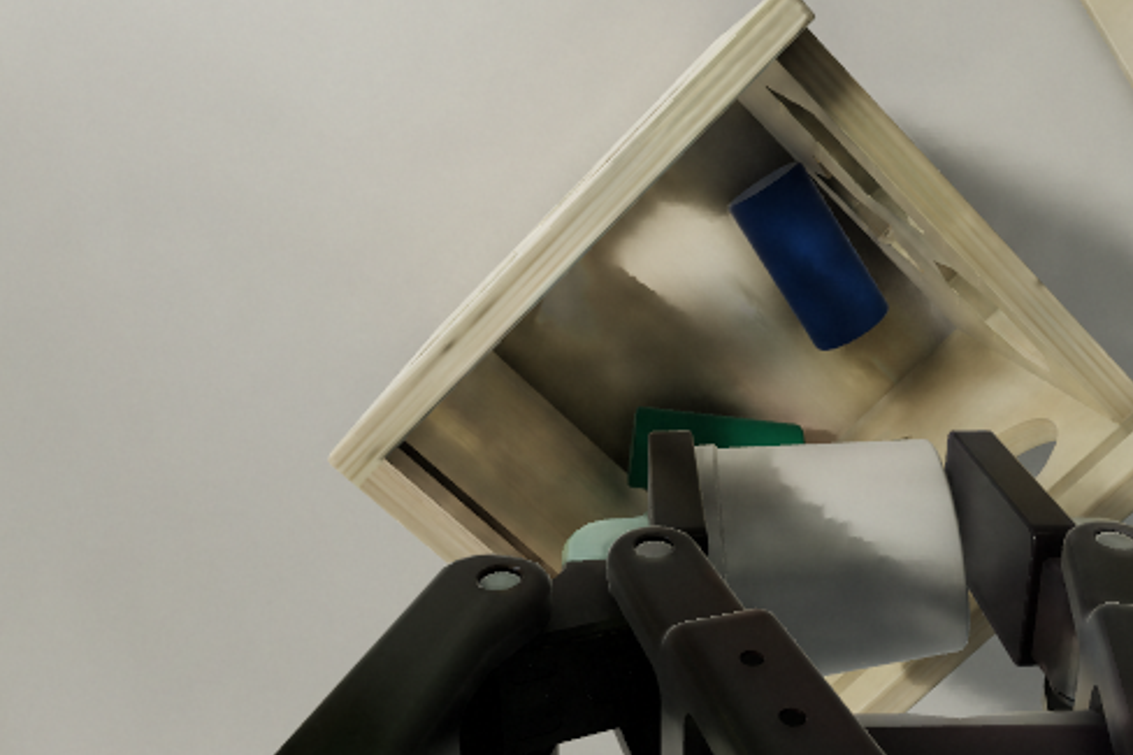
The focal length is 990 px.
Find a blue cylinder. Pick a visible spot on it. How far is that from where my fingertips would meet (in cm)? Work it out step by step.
Where the fingertips would meet: pixel (813, 484), depth ≈ 17.2 cm
Blue cylinder: pixel (809, 254), depth ≈ 31.8 cm
Ahead = object depth - fingertip depth = 31.8 - 17.2 = 14.6 cm
Right of the fingertips ≈ 2.1 cm
Down from the fingertips ≈ -5.6 cm
Distance = sqrt(ahead^2 + right^2 + down^2) = sqrt(14.6^2 + 2.1^2 + (-5.6)^2) = 15.8 cm
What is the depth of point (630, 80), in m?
0.337
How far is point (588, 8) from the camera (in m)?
0.331
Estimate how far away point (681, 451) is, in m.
0.155
